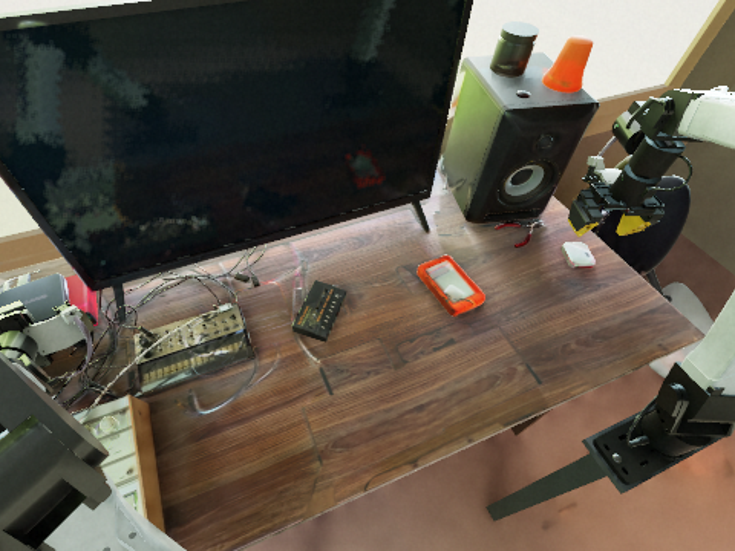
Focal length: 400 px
[request] What depth would a depth sensor at the camera report for the small white case near (573, 257) in cm?
[reply] Around 87.3 centimeters
[request] Out of the gold synth near (202, 352) and the speaker near (489, 124), which is closer in?
[reply] The gold synth
[request] Can you tell how far the orange hard drive near (461, 290) is from the camera in cm?
[reply] Around 79.4 centimeters
[request] distance camera the black television near (337, 88)
(Unit: cm)
[reply] Around 63.0 centimeters
[request] The spot at pixel (343, 101): less than 100 centimeters from camera?
[reply] Yes
[request] How far into the scene is the small black synth near (328, 308), counting from the camera in cm?
[reply] Around 74.8 centimeters
[request] Depth check: which is nearer the camera, the spot at pixel (287, 26) or the jar near (504, 65)?
[reply] The spot at pixel (287, 26)
